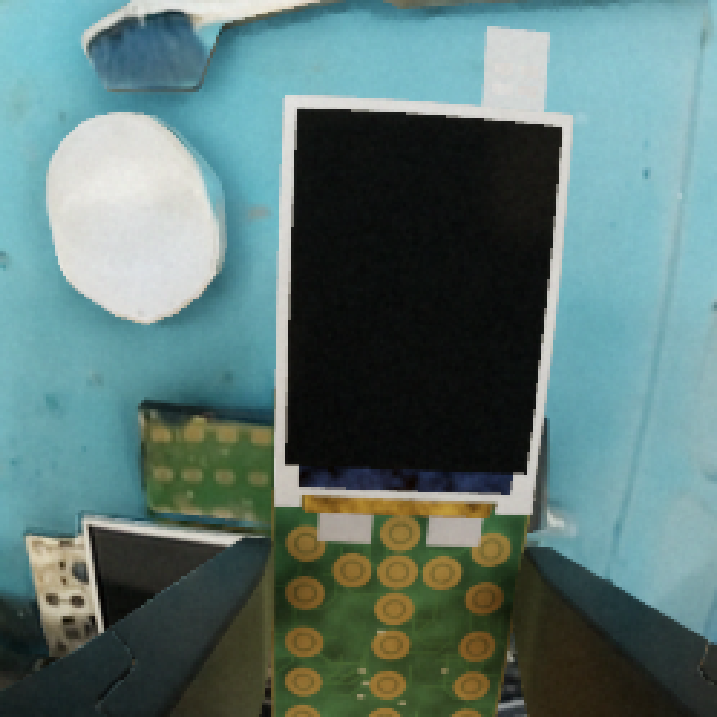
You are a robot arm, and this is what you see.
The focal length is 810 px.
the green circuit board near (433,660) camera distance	4.3 inches.
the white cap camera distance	6.6 inches.
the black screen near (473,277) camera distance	3.5 inches.
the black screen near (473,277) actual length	1.8 inches.
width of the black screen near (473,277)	1.3 inches.
